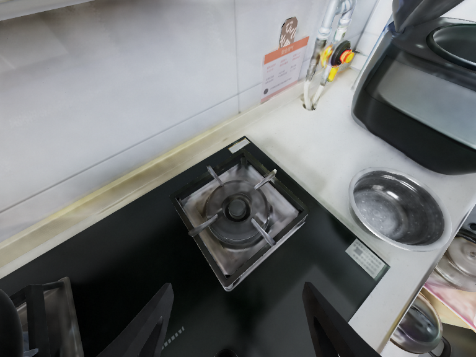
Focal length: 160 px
Relative to the gripper, where exactly is point [173, 77]: left/right, above/below, ahead/behind? Give it in meters. Just the number. Positive means left and down and forward. +0.124, -0.151, +0.305
What's the distance from the claw tips to the gas stove at pixel [176, 199]? Give it in meters. Just the number. 0.271
Could you tell me how far to the left or right the steel bowl at pixel [388, 208] is from the fingers? Give it in meters. Just the number. Use signs: + is left. -0.347
Along the line the hand is pointing, how far ahead of the fingertips does the steel bowl at pixel [388, 208] lie? Give it in meters. Just the number. 0.255
what is distance of point [344, 240] to the camera
Give it in meters. Just the number. 0.341
